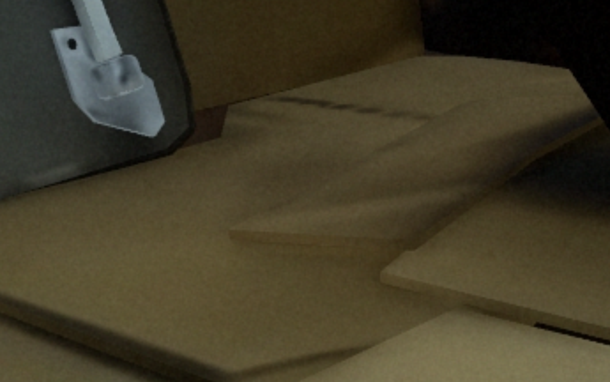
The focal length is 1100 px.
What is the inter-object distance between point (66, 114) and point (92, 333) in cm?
23.1

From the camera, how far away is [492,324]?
429 millimetres

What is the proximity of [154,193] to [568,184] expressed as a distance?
0.744 ft

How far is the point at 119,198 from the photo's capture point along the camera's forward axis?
0.611 m

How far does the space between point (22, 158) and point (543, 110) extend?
0.336 metres

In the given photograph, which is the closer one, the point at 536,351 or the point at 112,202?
the point at 536,351

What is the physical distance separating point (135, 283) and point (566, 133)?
0.982ft

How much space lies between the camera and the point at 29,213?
1.946 feet

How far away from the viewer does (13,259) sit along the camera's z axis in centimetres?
52.9

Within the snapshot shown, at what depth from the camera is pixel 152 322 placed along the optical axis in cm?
45.4

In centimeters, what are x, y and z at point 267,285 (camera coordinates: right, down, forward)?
(-1.6, 4.2, 48.7)

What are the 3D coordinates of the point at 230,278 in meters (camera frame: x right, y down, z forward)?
(-0.033, 0.039, 0.496)

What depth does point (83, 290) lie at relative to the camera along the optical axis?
1.604ft

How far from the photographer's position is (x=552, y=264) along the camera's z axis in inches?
18.82

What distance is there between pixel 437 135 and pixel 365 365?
312 mm

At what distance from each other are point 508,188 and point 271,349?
0.208 m

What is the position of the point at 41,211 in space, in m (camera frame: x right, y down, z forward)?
(-0.139, 0.011, 0.595)

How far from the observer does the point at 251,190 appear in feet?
2.032

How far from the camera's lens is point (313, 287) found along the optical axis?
0.483m
